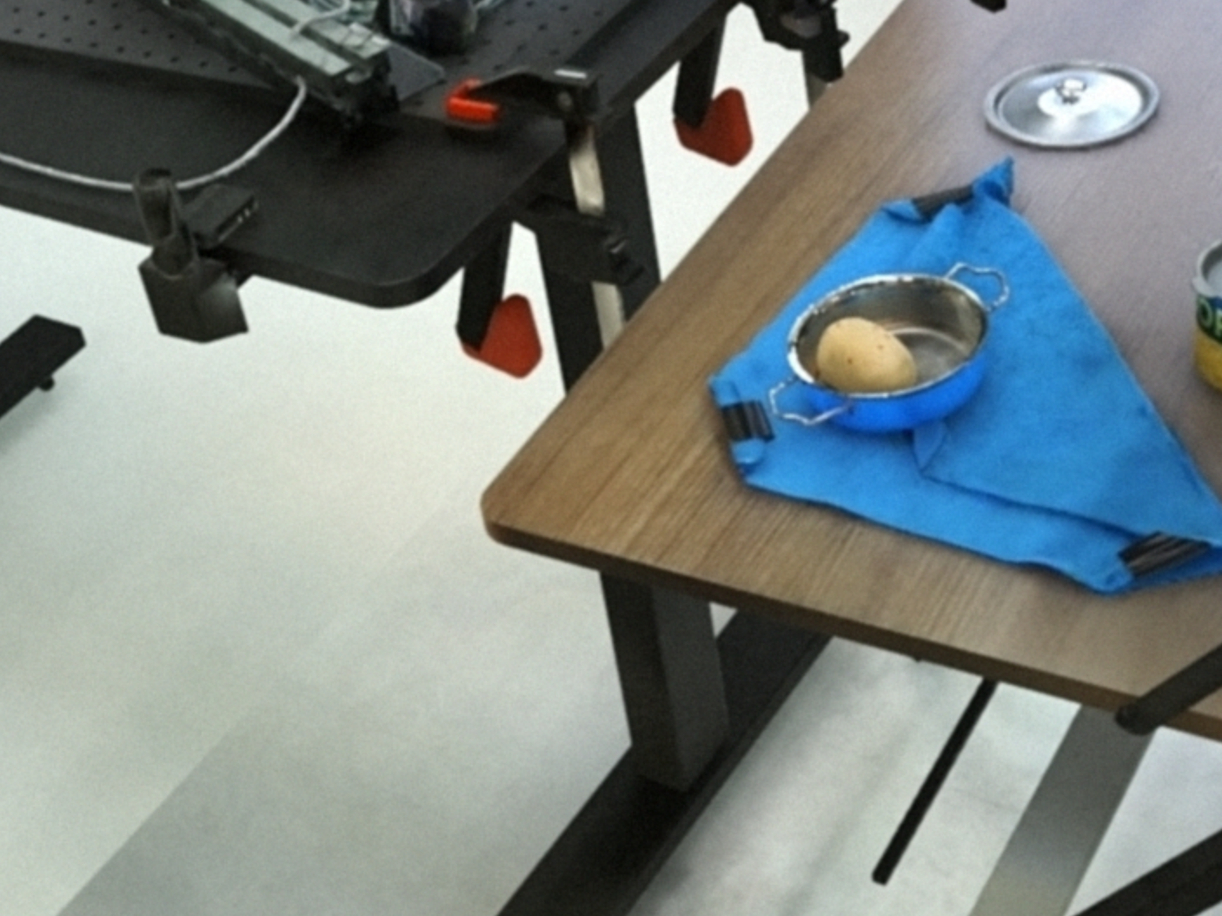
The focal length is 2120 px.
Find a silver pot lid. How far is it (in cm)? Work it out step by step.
Pixel: (1038, 108)
Endpoints: (983, 103), (1159, 103)
Span in the image = 1159 − 983 = 176 px
Physical span ≈ 9.9 cm
Depth = focal length × physical span ÷ span in the image = 2120 × 9.9 ÷ 176 = 119.2 cm
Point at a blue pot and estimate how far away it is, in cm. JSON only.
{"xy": [904, 301], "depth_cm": 110.5}
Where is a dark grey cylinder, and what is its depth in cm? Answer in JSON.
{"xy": [425, 18], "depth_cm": 129.9}
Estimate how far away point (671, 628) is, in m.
1.648
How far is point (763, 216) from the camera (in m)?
1.244
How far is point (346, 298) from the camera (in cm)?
117.8
